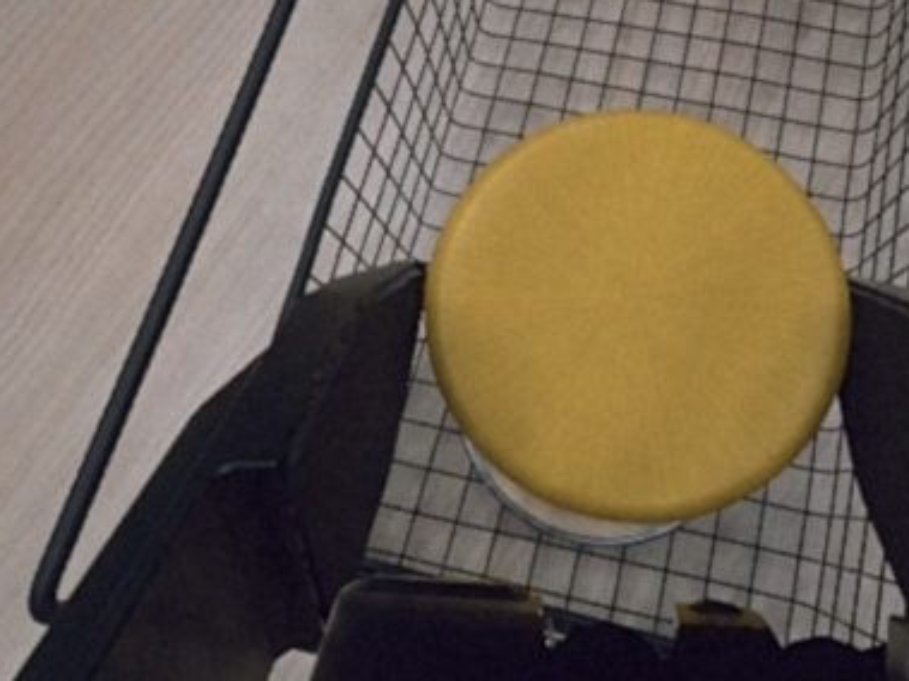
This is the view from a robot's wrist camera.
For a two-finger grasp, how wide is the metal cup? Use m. Around 0.057 m.
